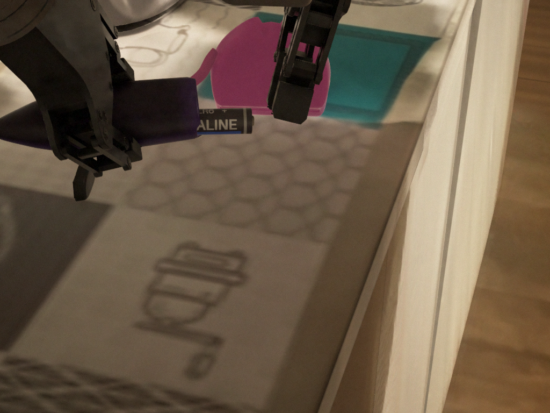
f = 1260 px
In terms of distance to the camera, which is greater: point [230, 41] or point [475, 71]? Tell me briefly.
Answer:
Point [475, 71] is further.
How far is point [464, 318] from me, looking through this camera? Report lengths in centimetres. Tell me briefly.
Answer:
The camera is 172.2 centimetres from point [464, 318].
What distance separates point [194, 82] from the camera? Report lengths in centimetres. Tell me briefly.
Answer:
64.9 centimetres.
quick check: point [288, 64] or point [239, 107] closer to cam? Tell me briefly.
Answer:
It looks like point [288, 64] is nearer.
